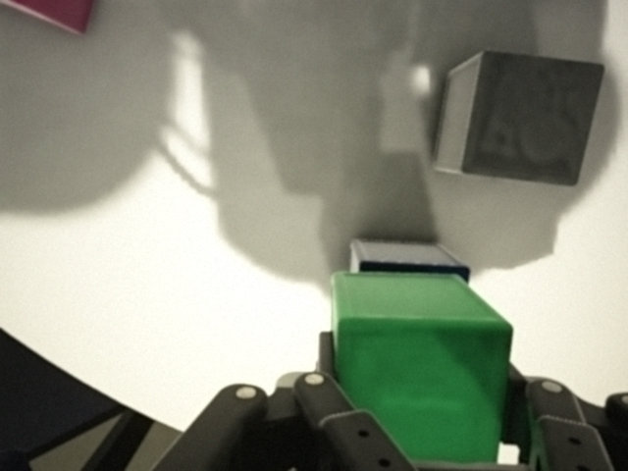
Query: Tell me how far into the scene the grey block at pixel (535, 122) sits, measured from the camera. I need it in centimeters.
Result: 18.5 cm
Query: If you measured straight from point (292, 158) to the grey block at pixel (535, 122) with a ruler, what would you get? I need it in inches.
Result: 4.8 in
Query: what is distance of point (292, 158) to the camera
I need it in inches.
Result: 9.5 in
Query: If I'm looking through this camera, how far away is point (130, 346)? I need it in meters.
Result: 0.264 m
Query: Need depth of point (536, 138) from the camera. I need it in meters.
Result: 0.186 m
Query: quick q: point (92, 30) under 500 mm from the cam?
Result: Yes
